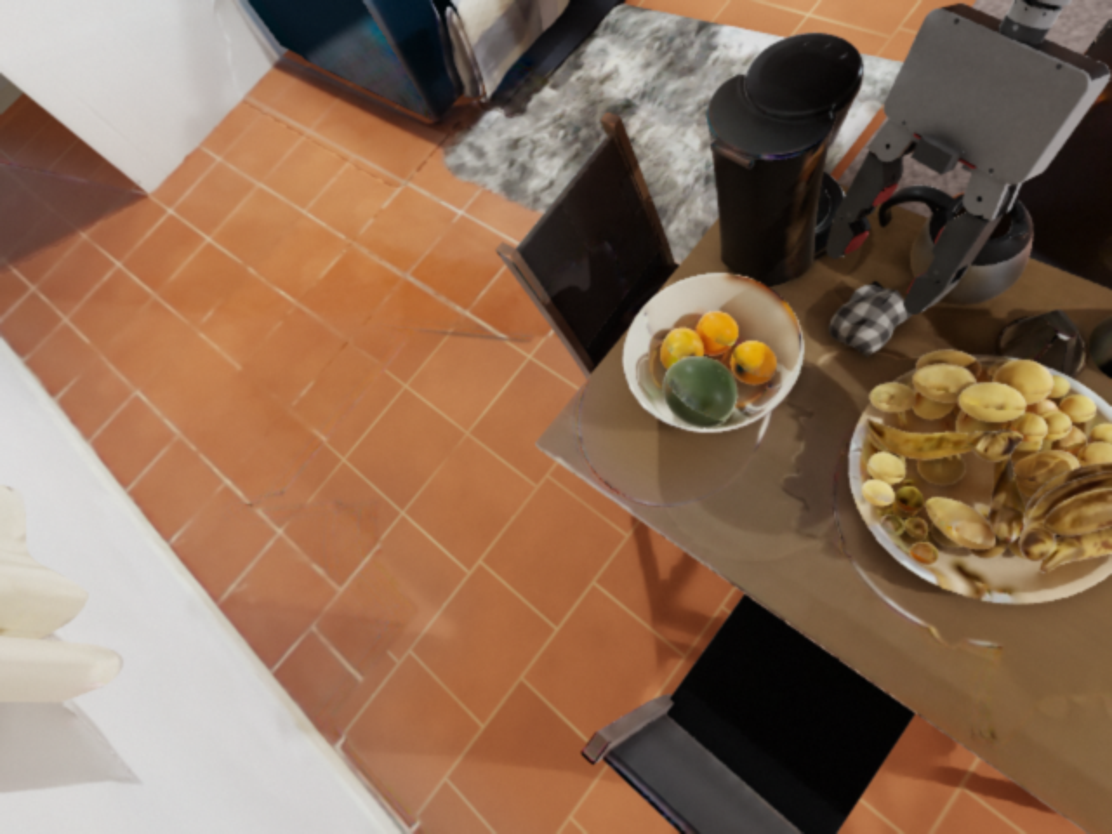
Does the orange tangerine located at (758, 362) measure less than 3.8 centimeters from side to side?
no
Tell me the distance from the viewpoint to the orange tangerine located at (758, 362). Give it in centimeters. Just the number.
95.4
